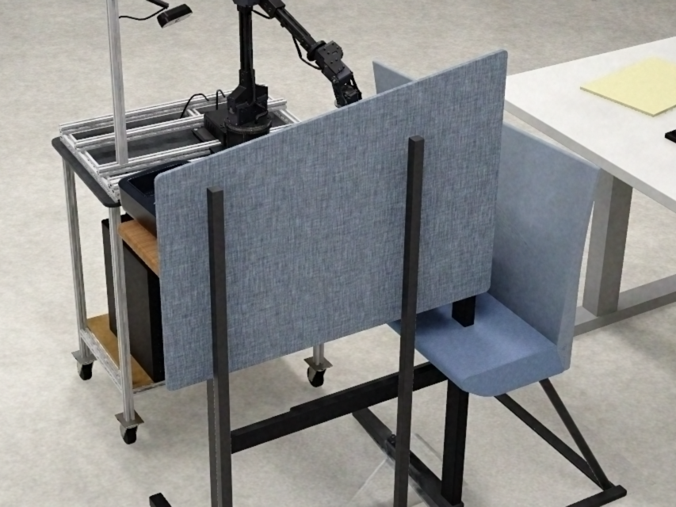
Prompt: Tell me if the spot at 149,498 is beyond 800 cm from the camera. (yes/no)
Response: no

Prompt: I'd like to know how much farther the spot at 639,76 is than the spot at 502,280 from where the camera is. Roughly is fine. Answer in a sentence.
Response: The spot at 639,76 is 46 cm farther back.

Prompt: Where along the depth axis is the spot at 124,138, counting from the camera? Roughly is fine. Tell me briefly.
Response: About 303 cm from the camera.

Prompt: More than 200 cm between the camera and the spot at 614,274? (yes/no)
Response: yes

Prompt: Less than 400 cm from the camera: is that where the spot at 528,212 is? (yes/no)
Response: yes

